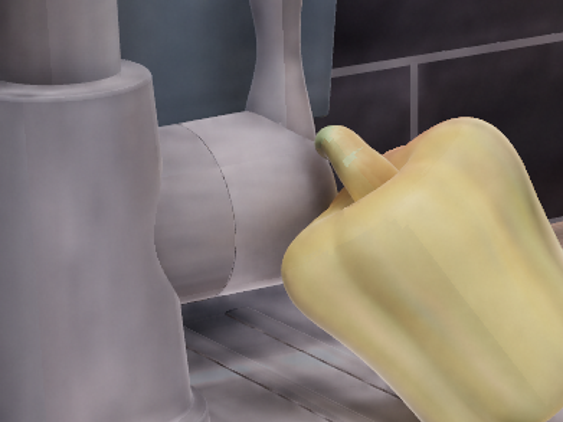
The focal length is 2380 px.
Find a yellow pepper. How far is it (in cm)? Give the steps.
Pixel: (451, 225)
Edge pixels: (327, 332), (545, 215)
Size in the image = √((545 - 327)² + (332 - 215)²) = 247 px
Physical size ≈ 4.7 cm
Depth = focal length · physical size / size in the image = 2380 · 4.7 / 247 = 45.3 cm
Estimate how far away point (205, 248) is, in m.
0.452
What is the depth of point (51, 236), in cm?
43.3
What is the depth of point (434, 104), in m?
0.580
